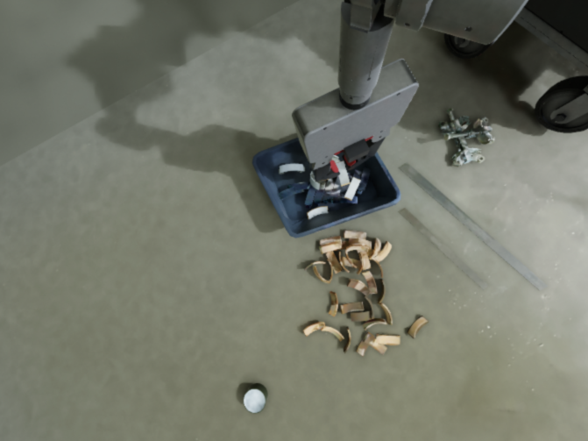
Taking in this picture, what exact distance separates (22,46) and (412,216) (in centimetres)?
147.8

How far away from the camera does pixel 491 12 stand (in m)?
0.13

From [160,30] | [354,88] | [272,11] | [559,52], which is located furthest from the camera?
[160,30]

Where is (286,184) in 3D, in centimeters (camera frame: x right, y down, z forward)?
(-1.1, -11.4, 70.4)

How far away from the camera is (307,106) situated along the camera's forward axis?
0.32 metres

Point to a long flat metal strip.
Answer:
(511,259)

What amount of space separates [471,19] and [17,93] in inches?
53.04

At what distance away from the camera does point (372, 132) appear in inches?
15.56

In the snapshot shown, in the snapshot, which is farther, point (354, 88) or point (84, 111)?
point (84, 111)

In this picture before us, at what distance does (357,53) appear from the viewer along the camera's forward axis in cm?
21.0

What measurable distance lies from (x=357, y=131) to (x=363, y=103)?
7.4cm

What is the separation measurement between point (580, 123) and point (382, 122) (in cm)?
62.3

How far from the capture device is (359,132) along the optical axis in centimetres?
37.3

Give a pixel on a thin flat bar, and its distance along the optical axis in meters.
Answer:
(409, 216), 0.646 meters

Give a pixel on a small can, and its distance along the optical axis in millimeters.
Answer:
[258,390], 643 millimeters

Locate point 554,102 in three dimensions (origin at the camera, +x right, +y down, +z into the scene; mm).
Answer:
(686, -312, 548)

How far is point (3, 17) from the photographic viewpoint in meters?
0.92

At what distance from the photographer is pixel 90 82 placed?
84.2 centimetres

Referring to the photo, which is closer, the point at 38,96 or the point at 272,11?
the point at 272,11

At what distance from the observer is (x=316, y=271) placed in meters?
0.65
